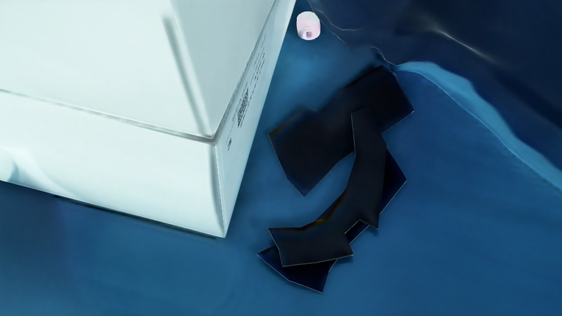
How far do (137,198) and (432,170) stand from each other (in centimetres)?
18.4

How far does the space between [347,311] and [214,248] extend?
0.283 feet

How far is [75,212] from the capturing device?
394mm

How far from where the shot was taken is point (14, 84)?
274 mm

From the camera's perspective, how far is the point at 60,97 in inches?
10.75

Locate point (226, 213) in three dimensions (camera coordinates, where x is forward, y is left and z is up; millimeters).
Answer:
(364, 31, -31)

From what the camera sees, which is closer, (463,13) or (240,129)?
(240,129)

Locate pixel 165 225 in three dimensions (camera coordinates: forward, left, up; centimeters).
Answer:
(39.1, 7.0, -4.1)

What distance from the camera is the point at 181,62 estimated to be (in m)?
0.231

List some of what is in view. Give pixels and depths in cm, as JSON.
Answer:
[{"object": "black cloth strip", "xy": [327, 135], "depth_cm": 41.3}, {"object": "pale pink bead", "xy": [305, 20], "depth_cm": 43.4}]

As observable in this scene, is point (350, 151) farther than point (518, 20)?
Yes

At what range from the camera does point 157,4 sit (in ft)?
0.686

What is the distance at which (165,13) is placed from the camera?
21.2 cm

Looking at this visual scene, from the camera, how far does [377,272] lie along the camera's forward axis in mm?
377

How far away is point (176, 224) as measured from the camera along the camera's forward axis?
15.20 inches

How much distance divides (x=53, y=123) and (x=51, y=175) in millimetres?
78

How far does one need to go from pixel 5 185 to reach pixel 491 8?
30.7cm

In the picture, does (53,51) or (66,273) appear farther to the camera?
(66,273)
